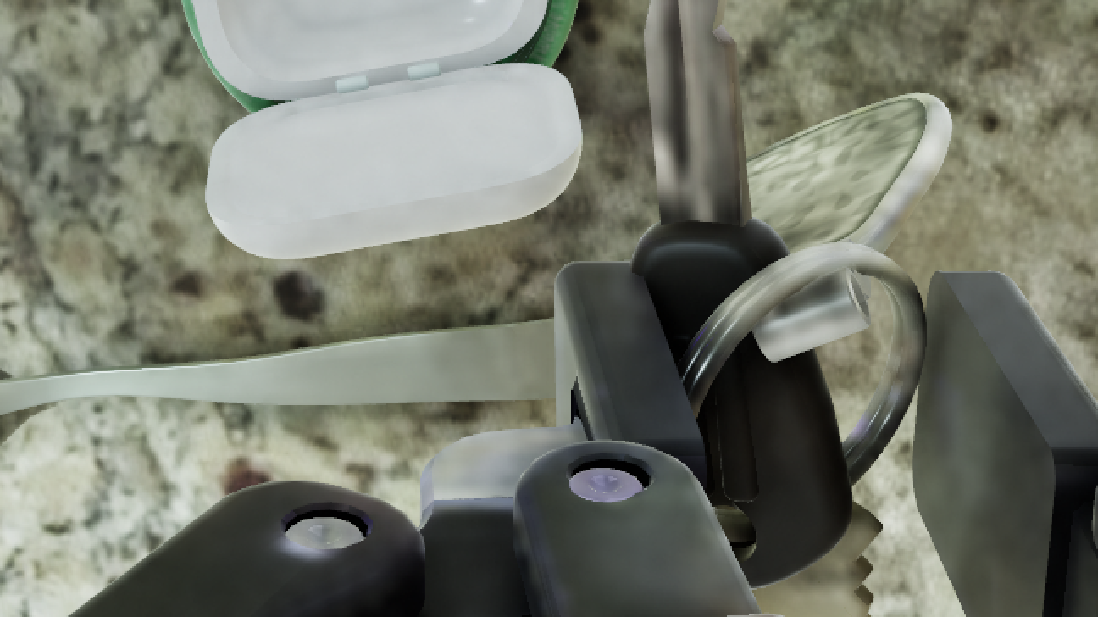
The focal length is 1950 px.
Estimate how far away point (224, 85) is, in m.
0.346
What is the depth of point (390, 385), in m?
0.372
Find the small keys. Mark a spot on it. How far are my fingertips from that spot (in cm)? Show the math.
Where the fingertips would meet: at (768, 381), depth ≈ 16.8 cm
Small keys: at (775, 480), depth ≈ 15.9 cm
Forward = object depth - fingertip depth = 15.9 - 16.8 = -0.9 cm
Right of the fingertips ≈ -0.1 cm
Down from the fingertips ≈ 0.7 cm
Distance = sqrt(forward^2 + right^2 + down^2) = sqrt((-0.9)^2 + (-0.1)^2 + 0.7^2) = 1.1 cm
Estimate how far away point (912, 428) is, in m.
0.381
